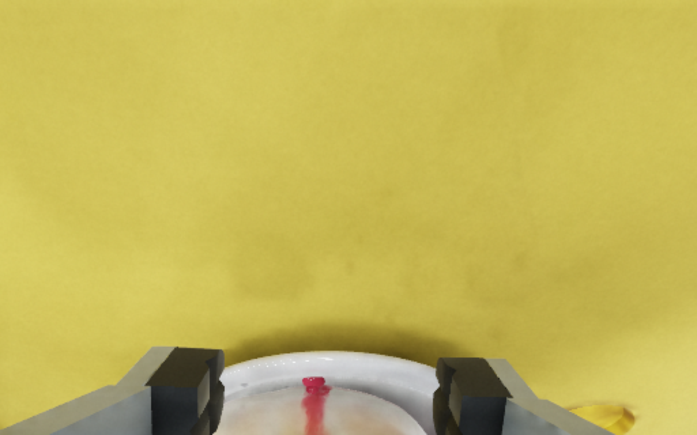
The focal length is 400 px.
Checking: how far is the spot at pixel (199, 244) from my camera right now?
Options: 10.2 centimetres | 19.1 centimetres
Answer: 10.2 centimetres
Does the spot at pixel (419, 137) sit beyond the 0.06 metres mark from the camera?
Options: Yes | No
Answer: Yes
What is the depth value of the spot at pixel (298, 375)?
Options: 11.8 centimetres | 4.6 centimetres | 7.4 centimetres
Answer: 11.8 centimetres
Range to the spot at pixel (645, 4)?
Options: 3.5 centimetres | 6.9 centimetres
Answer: 6.9 centimetres
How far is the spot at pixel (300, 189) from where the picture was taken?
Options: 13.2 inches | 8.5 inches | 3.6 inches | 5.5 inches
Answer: 3.6 inches
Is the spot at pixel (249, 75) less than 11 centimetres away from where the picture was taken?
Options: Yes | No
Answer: Yes
